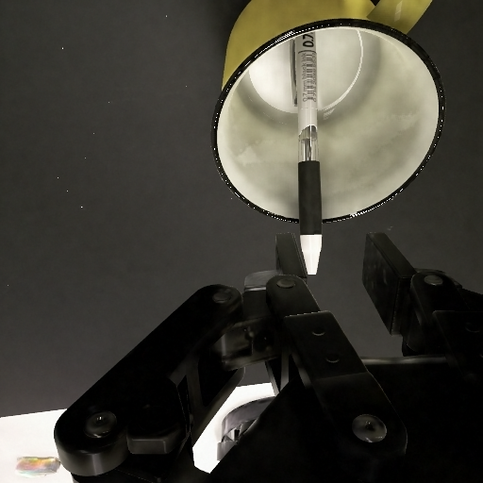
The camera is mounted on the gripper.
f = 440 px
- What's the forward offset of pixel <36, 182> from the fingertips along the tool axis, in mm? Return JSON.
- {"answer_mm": 144}
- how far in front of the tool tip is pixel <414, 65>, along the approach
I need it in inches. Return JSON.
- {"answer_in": 1.1}
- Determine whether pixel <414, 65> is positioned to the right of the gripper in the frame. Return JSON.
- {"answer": true}
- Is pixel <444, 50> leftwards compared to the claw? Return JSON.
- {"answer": false}
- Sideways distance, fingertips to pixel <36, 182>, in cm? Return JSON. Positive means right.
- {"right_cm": -17.5}
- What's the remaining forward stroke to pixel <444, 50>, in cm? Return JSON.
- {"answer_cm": 11.2}
